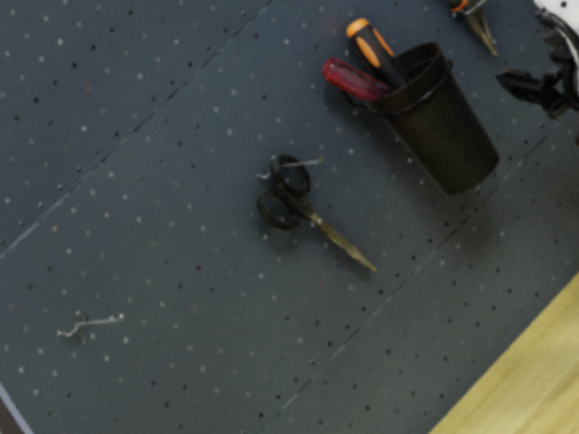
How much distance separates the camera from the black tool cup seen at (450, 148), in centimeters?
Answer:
about 358 cm
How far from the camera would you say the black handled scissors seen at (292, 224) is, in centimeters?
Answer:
about 356 cm
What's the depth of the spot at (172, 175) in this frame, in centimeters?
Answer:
about 351 cm
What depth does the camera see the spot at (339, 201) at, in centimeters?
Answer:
about 363 cm
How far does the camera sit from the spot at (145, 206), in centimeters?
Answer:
about 349 cm
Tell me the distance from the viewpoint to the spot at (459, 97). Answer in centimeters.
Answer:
about 358 cm
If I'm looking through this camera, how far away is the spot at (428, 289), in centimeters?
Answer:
about 370 cm
